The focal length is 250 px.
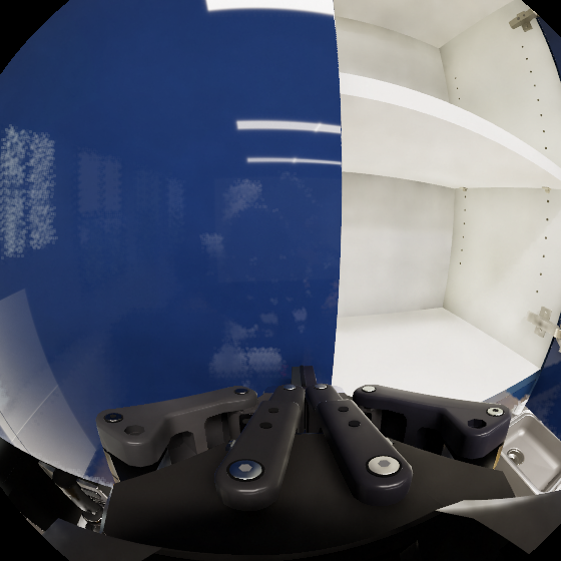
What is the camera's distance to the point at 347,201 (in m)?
0.465

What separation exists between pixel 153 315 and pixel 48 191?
0.364 ft

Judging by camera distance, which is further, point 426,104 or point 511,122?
point 511,122

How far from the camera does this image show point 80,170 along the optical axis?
10.3 cm

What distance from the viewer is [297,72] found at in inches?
3.97

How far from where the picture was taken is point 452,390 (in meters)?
0.263

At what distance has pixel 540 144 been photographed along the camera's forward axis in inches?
8.08

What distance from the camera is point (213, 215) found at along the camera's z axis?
119 millimetres

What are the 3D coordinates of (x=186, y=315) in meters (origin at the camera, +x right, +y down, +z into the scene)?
(-0.053, 0.019, 0.132)

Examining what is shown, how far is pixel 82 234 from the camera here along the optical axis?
11.3 centimetres

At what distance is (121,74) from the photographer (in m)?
0.089

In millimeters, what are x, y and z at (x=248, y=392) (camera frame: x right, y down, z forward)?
(-12, 41, 85)

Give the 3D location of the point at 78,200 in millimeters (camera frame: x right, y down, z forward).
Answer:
(-120, -46, 108)

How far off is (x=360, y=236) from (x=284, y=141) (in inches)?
16.06

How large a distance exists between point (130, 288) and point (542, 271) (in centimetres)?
54.6

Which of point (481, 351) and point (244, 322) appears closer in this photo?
point (244, 322)

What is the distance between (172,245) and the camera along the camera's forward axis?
0.121m

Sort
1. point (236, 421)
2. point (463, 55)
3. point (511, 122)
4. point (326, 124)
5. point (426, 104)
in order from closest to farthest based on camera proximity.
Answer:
point (236, 421) → point (326, 124) → point (426, 104) → point (511, 122) → point (463, 55)

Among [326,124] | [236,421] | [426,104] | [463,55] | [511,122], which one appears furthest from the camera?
[463,55]

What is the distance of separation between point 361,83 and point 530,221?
0.411 m

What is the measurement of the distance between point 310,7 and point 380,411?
220mm

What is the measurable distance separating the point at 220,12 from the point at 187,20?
21mm

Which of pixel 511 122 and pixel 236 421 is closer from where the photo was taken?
pixel 236 421
